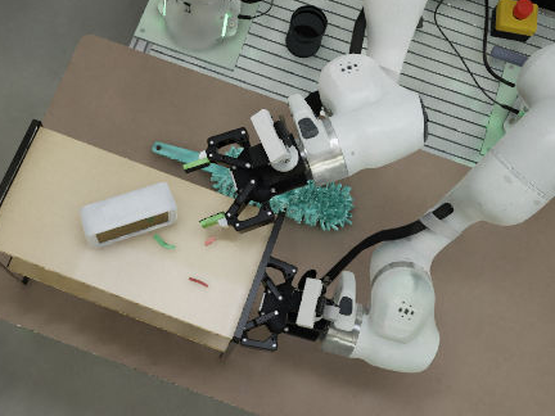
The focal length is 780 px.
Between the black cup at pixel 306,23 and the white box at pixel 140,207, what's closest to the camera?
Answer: the white box
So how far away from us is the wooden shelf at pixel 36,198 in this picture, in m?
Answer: 1.14m
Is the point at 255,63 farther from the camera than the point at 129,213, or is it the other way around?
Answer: the point at 255,63
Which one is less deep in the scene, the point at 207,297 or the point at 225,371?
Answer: the point at 207,297
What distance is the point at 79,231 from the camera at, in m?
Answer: 1.14m
